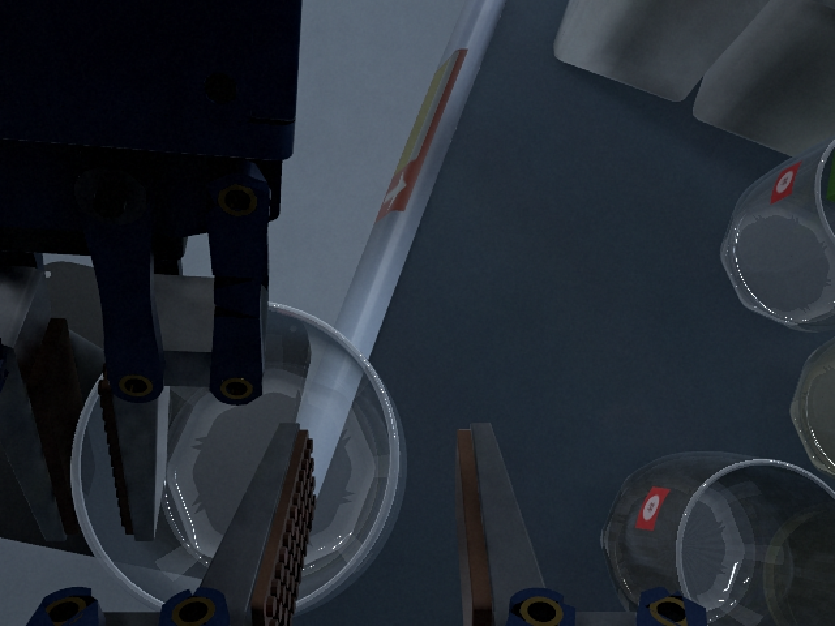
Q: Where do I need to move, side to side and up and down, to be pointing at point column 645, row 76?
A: 129 millimetres to the right, 57 millimetres up
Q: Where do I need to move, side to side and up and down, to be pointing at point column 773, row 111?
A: 189 millimetres to the right, 42 millimetres up
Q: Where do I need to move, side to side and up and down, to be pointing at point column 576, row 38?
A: 90 millimetres to the right, 77 millimetres up
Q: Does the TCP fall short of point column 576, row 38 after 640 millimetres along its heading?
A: No
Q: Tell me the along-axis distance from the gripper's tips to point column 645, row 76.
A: 287 millimetres
